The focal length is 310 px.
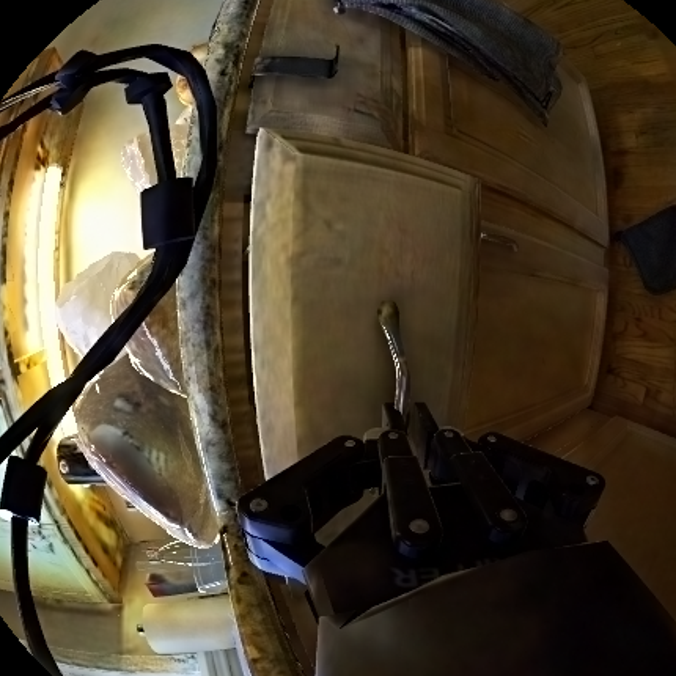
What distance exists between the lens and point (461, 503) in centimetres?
7.8

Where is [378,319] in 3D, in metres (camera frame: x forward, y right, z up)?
(0.164, 0.022, 0.010)

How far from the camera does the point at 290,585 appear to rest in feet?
0.597

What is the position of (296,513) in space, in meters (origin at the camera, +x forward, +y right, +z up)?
(0.074, -0.012, -0.048)

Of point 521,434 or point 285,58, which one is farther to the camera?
point 521,434

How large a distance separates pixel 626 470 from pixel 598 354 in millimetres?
299

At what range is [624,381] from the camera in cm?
54.0

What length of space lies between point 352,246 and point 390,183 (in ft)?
0.144

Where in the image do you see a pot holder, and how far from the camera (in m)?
(657, 246), 0.417 m

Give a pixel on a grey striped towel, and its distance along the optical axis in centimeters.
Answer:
(519,58), 22.7 centimeters

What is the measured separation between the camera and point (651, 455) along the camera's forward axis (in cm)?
31.2

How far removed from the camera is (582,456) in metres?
0.352

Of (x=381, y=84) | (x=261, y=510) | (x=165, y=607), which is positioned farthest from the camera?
(x=165, y=607)

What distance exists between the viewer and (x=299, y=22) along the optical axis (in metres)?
0.192

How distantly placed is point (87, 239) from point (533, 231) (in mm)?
1051

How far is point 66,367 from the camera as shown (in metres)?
0.653

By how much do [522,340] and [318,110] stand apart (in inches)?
15.26

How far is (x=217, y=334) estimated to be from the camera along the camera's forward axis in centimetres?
22.0

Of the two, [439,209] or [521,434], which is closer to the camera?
[439,209]
